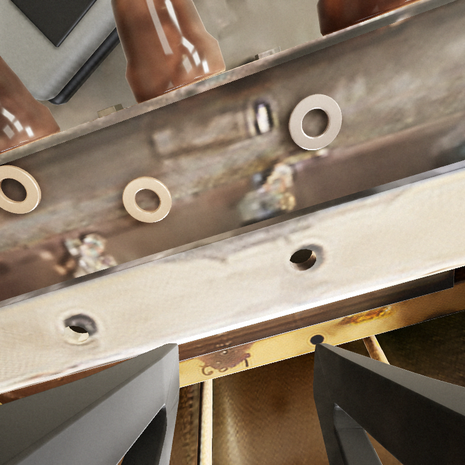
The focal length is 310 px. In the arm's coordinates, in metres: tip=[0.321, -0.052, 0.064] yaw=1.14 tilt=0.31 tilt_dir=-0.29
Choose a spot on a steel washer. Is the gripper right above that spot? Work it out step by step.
Steel washer: at (322, 99)
Spot straight below the gripper: (237, 275)
Offset right in the image: about 0.038 m
Offset up in the image: about 0.056 m
Image right, in the arm's axes = (cos(yaw), sin(yaw)) = (cos(1.14), sin(1.14)) = (0.418, 0.909)
Image up, in the arm's axes = (-sin(yaw), cos(yaw)) = (-0.909, 0.418)
Move = offset right * image right + offset up * image up = 0.038 * (0.418, 0.909) + 0.056 * (-0.909, 0.418) = (-0.035, 0.058) m
Target = tip + move = (0.321, -0.052) + (-0.035, 0.058) = (0.286, 0.006) m
Length of the move = sqrt((-0.035)^2 + 0.058^2) = 0.068 m
Lined up (within 0.02 m)? 0.068 >= 0.02, so no
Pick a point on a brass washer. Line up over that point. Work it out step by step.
Brass washer: at (136, 186)
Spot straight below the gripper: (237, 275)
Offset right in the image: about -0.044 m
Offset up in the image: about 0.018 m
Image right, in the arm's axes = (cos(yaw), sin(yaw)) = (cos(1.14), sin(1.14)) = (0.418, 0.909)
Image up, in the arm's axes = (-sin(yaw), cos(yaw)) = (-0.909, 0.418)
Move = offset right * image right + offset up * image up = -0.044 * (0.418, 0.909) + 0.018 * (-0.909, 0.418) = (-0.035, -0.032) m
Target = tip + move = (0.321, -0.052) + (-0.035, -0.032) = (0.286, -0.084) m
Length of the move = sqrt((-0.035)^2 + (-0.032)^2) = 0.047 m
Already lined up (within 0.02 m)? 0.047 >= 0.02, so no
